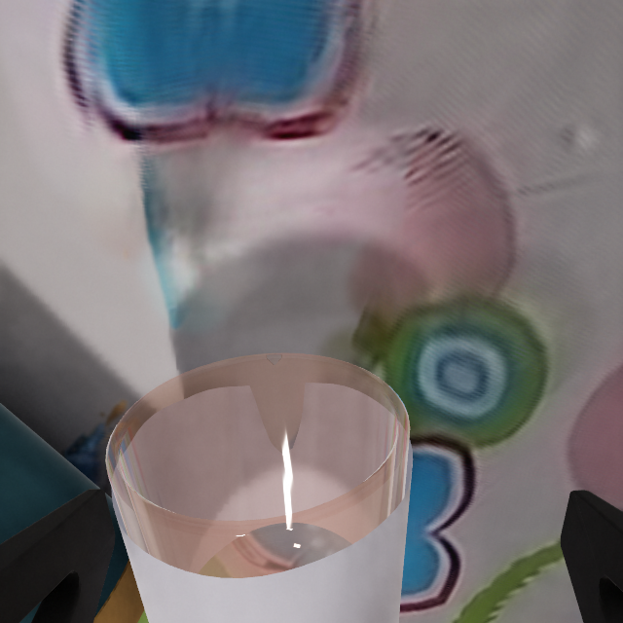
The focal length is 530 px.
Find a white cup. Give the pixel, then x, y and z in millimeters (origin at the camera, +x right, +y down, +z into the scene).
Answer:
(246, 491), at (-20, 57, 167)

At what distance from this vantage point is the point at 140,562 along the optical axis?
10.6cm

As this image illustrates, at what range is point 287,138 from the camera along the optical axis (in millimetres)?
135

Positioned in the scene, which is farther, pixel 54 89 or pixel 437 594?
pixel 437 594

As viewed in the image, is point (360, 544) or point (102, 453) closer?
point (360, 544)

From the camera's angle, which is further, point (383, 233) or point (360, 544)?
point (383, 233)

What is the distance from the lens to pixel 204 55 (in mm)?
128

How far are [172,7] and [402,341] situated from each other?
0.341 feet

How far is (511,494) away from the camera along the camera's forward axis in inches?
6.88

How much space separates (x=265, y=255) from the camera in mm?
146

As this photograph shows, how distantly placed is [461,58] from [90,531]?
13.0cm

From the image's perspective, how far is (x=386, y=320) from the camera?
15.3 cm

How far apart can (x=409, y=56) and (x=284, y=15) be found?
0.031 m

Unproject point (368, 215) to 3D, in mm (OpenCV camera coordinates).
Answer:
(15, -26, 141)

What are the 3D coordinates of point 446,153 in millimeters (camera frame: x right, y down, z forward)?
(34, -40, 135)

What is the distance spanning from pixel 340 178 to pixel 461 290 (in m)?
0.046

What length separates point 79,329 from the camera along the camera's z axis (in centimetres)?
15.6

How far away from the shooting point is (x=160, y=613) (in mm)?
111
